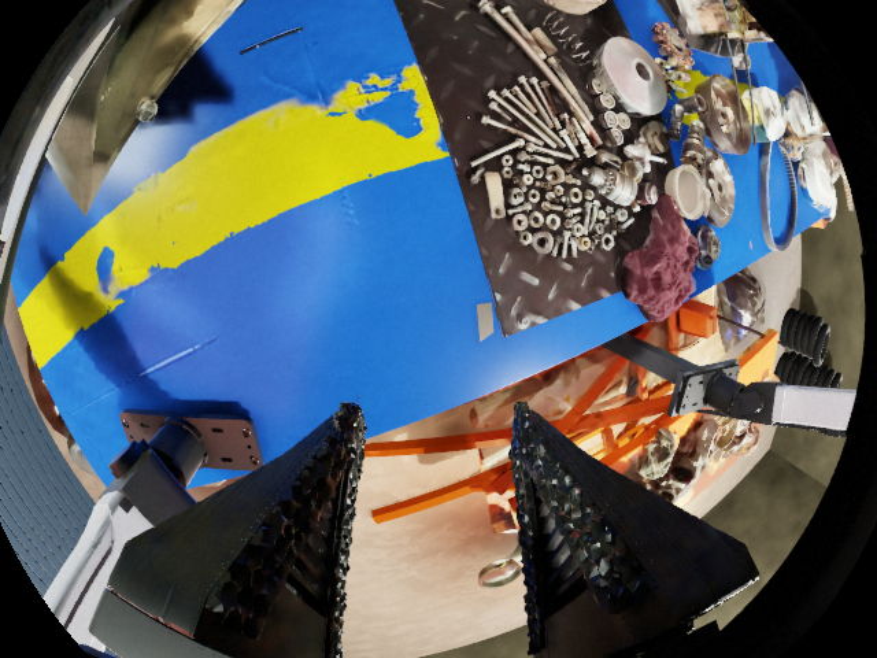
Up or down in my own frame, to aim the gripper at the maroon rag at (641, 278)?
down
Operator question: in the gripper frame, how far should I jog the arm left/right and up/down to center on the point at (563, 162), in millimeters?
right 135 / up 80
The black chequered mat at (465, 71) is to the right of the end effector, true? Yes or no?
Yes
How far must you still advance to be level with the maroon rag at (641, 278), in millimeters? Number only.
242
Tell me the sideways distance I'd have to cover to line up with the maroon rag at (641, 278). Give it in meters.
right 0.236
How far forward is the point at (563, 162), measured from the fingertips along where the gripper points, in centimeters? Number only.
28.1
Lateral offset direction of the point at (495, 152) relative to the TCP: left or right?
right
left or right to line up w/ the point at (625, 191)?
right
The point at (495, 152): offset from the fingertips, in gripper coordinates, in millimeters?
right 55 / up 83 / forward 257
